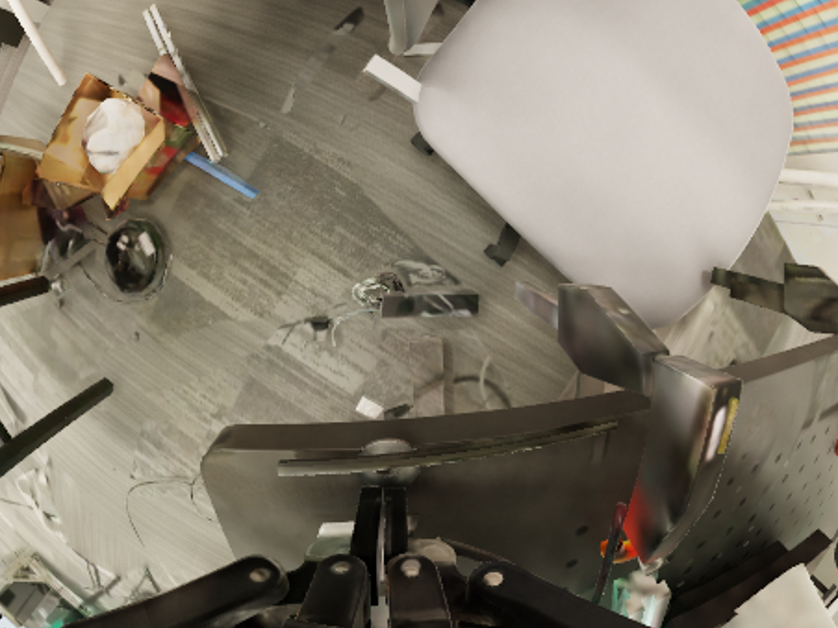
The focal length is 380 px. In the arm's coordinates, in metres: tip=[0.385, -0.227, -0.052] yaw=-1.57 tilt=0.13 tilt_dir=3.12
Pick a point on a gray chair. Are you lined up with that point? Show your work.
Gray chair: pixel (688, 152)
Where the gripper would land: (385, 490)
Offset right in the picture ≈ 0.318 m
Offset up in the picture ≈ 0.195 m
Picture right, in the arm's axes = (cos(yaw), sin(yaw)) = (cos(-1.57), sin(-1.57)) = (0.001, -1.000)
Picture up, in the arm's axes = (-sin(yaw), cos(yaw)) = (1.000, 0.001)
Move = offset right * picture right + offset up * picture up = 0.318 * (0.001, -1.000) + 0.195 * (1.000, 0.001) = (0.195, -0.318) m
Target = tip + move = (0.385, -0.227) + (0.195, -0.318) = (0.580, -0.545) m
Distance to move = sqrt(0.195^2 + (-0.318)^2) = 0.373 m
Lined up (within 0.02 m)? 0.373 >= 0.02, so no
